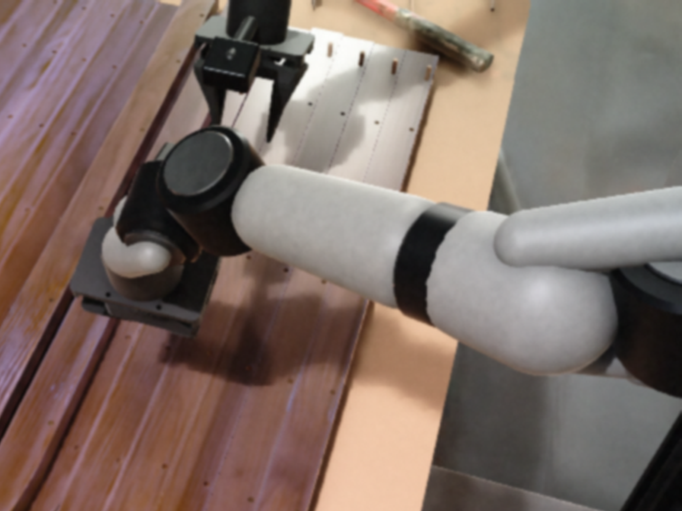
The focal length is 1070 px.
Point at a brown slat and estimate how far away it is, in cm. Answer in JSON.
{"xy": [249, 313], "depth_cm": 102.5}
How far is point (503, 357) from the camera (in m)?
0.513
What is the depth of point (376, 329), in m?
1.045
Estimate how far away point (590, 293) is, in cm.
48.7
